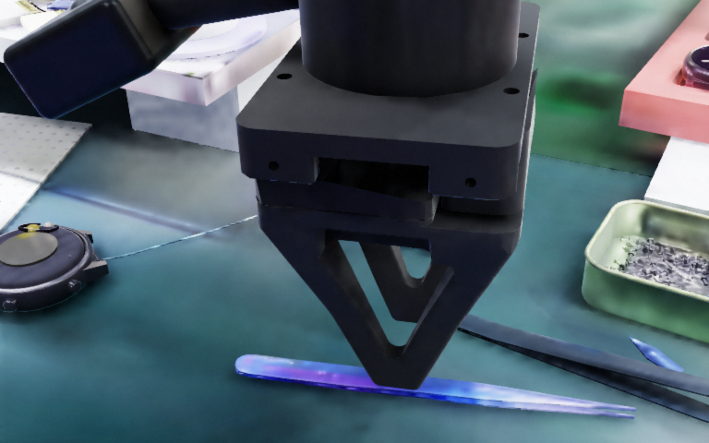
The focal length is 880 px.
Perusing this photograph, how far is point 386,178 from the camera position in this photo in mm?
224

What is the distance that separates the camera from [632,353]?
0.310 m

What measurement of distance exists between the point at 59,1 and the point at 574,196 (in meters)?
0.252

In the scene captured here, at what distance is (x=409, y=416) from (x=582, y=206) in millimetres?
154

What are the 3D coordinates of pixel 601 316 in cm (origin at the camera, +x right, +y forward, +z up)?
(9.1, 32.7, -3.5)

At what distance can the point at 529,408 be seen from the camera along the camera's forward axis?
285 millimetres

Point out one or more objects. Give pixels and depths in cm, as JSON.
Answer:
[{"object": "black tweezers", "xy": [611, 365], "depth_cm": 29.4}]

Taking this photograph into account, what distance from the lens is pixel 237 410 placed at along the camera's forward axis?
0.289m

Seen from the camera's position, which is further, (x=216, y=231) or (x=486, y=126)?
(x=216, y=231)

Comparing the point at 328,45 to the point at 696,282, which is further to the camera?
the point at 696,282

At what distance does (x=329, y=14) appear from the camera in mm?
209

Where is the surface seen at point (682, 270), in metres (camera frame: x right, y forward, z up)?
(0.127, 0.343, -0.019)

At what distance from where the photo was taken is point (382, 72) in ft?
0.686

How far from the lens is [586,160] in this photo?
431 millimetres

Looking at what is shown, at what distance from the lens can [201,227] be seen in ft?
1.261

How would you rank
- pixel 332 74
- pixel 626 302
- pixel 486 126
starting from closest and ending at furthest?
1. pixel 486 126
2. pixel 332 74
3. pixel 626 302

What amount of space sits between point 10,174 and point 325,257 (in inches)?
9.57

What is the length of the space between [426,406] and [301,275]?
75mm
